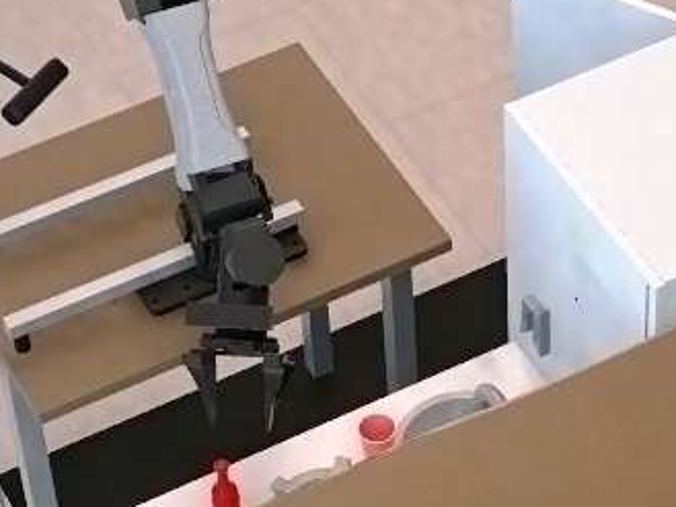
Distance from the spot at pixel [227, 74] to the spot at pixel [1, 167] in meters?
=> Approx. 0.30 m.
Distance from the spot at pixel [607, 35] to the spot at pixel [27, 214] in meters?
=> Approx. 0.70 m.
Distance from the spot at pixel [280, 142] to the spot at pixel [670, 354] in meters?
=> Approx. 0.69 m.
